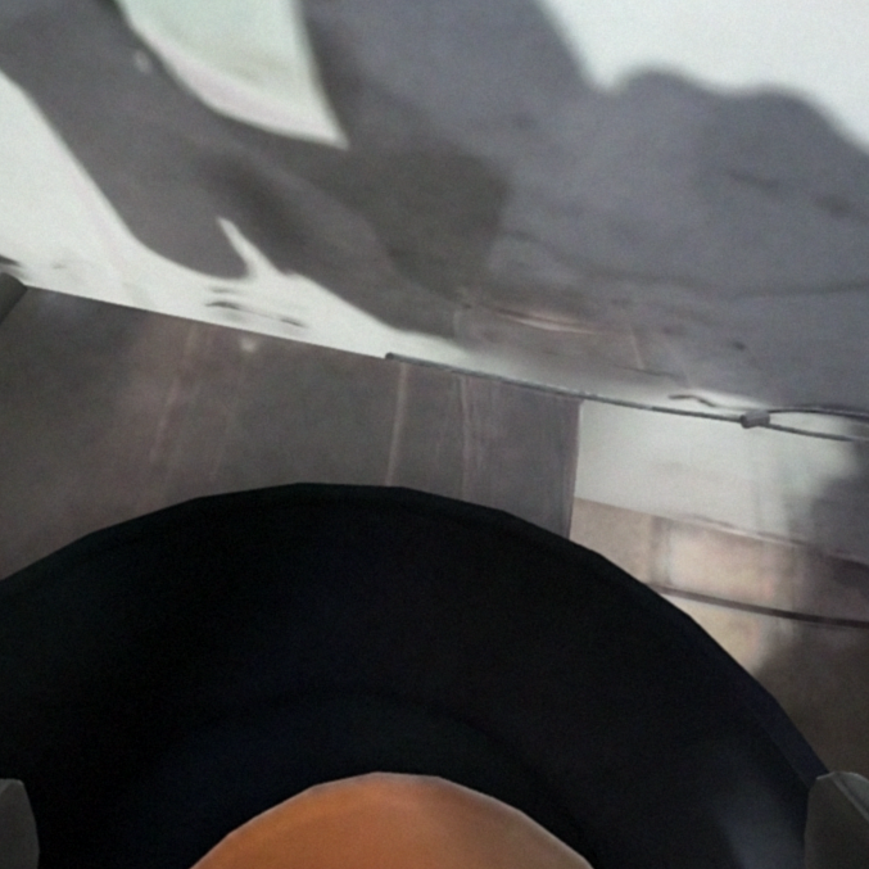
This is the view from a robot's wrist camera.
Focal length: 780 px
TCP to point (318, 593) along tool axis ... 6cm
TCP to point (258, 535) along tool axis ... 6cm
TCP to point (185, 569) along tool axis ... 5cm
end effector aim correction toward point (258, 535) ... 3cm to the left; 0cm up
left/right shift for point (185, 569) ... 4cm to the left
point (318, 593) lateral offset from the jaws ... 2cm to the left
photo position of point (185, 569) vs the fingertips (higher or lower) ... higher
